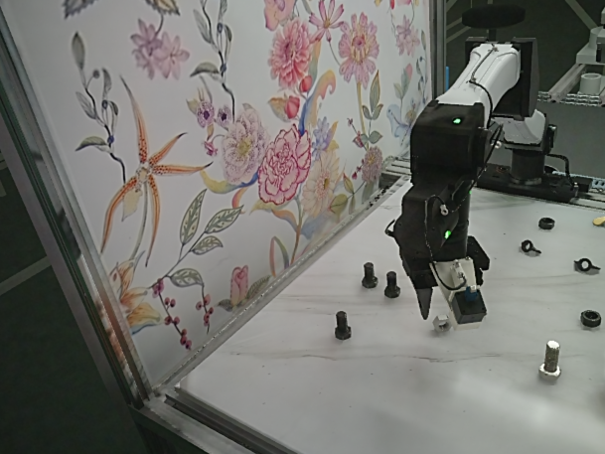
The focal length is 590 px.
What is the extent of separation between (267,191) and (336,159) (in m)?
0.213

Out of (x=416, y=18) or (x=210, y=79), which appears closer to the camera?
(x=210, y=79)

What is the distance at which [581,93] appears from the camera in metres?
1.582

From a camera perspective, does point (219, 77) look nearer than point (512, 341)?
No

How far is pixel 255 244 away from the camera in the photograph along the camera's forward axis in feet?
3.360

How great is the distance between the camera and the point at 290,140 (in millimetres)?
1043

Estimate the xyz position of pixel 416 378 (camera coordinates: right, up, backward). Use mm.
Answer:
(150, -199, -772)

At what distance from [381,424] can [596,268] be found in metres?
0.445

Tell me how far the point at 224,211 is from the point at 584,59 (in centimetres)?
127.2

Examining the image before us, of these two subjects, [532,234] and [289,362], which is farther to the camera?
[532,234]

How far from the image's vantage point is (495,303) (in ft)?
2.890

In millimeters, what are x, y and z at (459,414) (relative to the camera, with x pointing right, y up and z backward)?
(191, -228, -713)

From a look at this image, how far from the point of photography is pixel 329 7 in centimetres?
105.8

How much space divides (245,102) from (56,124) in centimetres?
32.8

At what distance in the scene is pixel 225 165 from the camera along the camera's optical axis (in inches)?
36.31

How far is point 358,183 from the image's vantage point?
126.2 centimetres

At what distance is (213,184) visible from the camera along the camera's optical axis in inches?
35.81

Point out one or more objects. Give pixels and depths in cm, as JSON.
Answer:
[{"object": "silver screw", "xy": [551, 359], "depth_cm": 72.7}]
